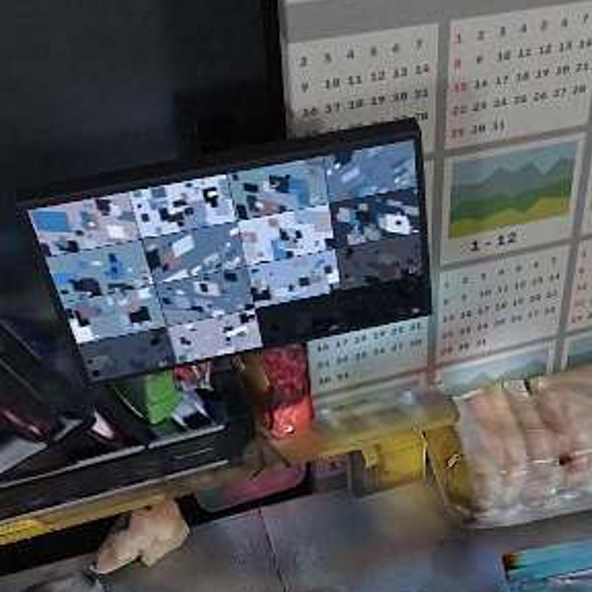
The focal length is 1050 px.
- spatial distance pixel (479, 350) to pixel (311, 29) (feet): 2.3
- spatial distance pixel (175, 566) to pixel (210, 465) (feet): 0.8
- spatial distance pixel (467, 81) to pixel (101, 62) (feet): 1.8
- range to pixel (175, 566) (feet): 5.9
- viewer distance to pixel (311, 29) (feet): 4.5
- pixel (101, 62) distance from lens (feet): 5.2
